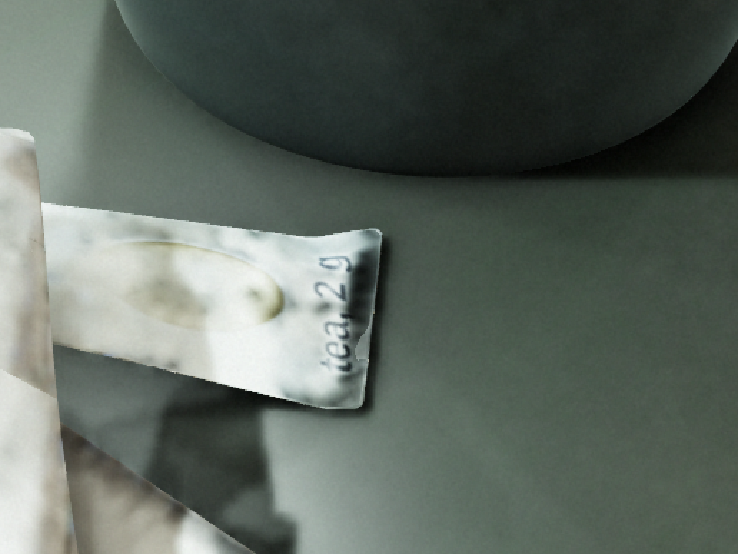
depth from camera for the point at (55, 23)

about 339 mm

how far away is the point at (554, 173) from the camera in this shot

about 308 mm

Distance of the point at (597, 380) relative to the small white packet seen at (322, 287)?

about 59 mm

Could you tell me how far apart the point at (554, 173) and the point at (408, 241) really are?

about 39 mm

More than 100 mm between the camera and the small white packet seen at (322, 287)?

yes

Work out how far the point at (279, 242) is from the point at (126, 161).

about 47 mm

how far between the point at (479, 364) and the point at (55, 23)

about 143 mm

